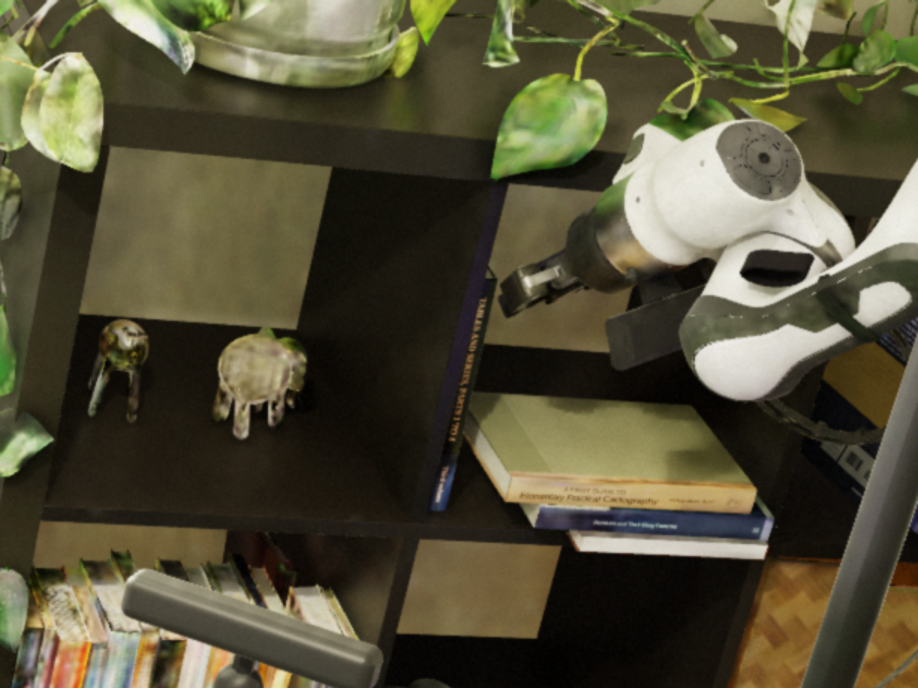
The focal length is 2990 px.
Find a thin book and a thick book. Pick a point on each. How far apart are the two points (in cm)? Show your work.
Thin book: at (653, 544), depth: about 273.0 cm
Thick book: at (673, 445), depth: about 279.0 cm
Gap across the image: about 9.3 cm
Depth gap = 279.0 - 273.0 = 6.0 cm
Total distance = sqrt(gap across the image^2 + depth gap^2) = sqrt(9.3^2 + 6.0^2) = 11.1 cm
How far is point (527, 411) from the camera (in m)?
2.79
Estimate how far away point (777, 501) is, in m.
2.79
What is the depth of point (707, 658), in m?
2.89
